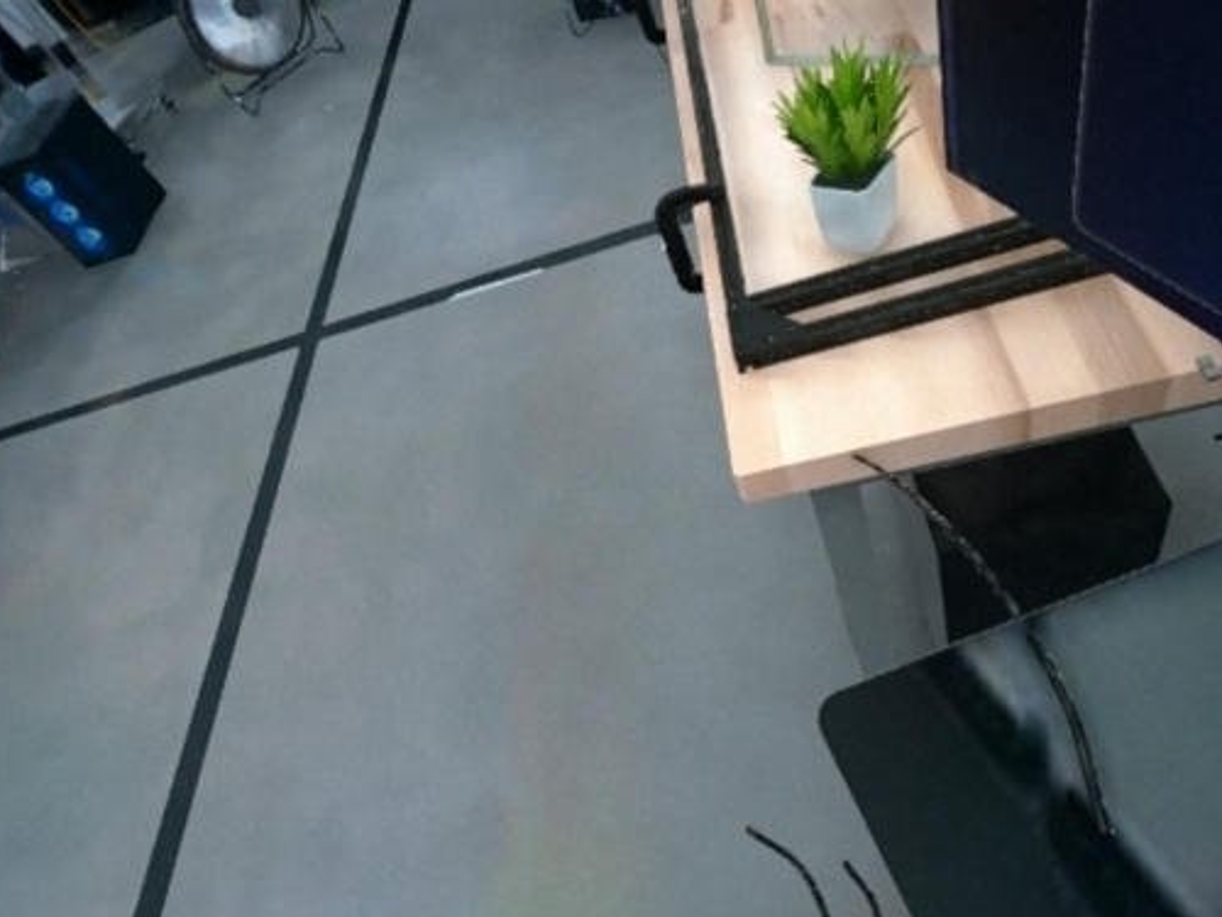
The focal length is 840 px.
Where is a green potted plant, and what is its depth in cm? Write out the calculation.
Position in the image: (856, 140)
Edge pixels: (831, 50), (886, 234)
Size in pixels = sqrt((886 - 831)^2 + (234 - 50)^2) = 192 px
Actual size ≈ 16.1 cm
Distance = focal length * actual size / size in pixels = 840 * 16.1 / 192 = 70.4 cm
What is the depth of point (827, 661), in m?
1.397
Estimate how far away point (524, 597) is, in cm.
170.5
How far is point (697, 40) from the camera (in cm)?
103.9
